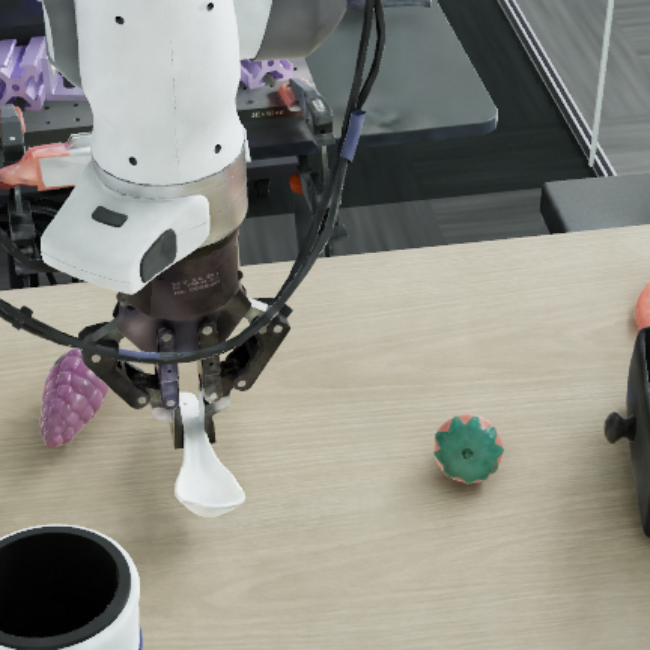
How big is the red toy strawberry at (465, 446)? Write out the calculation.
Actual span ≈ 4.5 cm
Endpoints: (443, 424), (492, 473)
Span in the image = √((492 − 443)² + (473 − 424)²) = 69 px
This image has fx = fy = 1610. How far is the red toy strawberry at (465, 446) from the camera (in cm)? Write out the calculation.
Depth = focal length × actual span / span in the image = 1610 × 4.5 / 69 = 105.0 cm
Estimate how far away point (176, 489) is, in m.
1.005
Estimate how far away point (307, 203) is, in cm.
150.6
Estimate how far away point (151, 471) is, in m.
1.072
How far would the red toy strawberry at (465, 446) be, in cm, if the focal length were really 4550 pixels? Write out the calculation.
Depth = focal length × actual span / span in the image = 4550 × 4.5 / 69 = 296.7 cm
